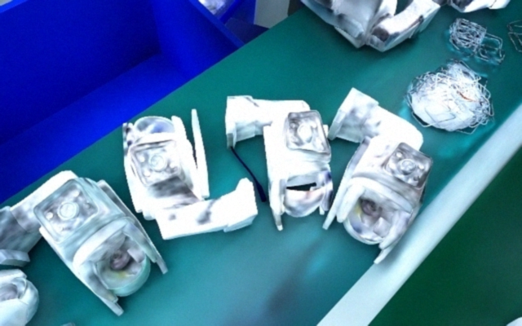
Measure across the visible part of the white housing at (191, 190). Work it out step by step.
Actual size ≈ 16.8 cm
Edges: (178, 117), (199, 233)
Apparent size = √((199 − 178)² + (233 − 117)²) = 118 px
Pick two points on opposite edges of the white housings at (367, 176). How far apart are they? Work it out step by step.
Actual size ≈ 18.4 cm
Edges: (337, 221), (405, 120)
Apparent size = √((405 − 337)² + (221 − 120)²) = 122 px
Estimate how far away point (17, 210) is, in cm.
45.0
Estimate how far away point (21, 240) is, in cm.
45.4
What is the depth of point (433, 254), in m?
0.525
